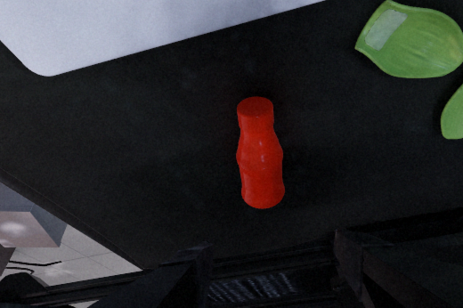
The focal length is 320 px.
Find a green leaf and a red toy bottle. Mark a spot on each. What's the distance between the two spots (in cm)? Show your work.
Green leaf: at (411, 34), depth ≈ 15.5 cm
Red toy bottle: at (267, 190), depth ≈ 20.4 cm
Offset in the image plane ≈ 10.7 cm
Depth offset = 20.4 - 15.5 = 4.9 cm
Total distance = √(offset in the image plane² + depth offset²) = √(10.7² + 4.9²) = 11.8 cm
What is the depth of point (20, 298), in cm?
41.2
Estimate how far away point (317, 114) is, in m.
0.197
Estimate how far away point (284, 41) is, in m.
0.159
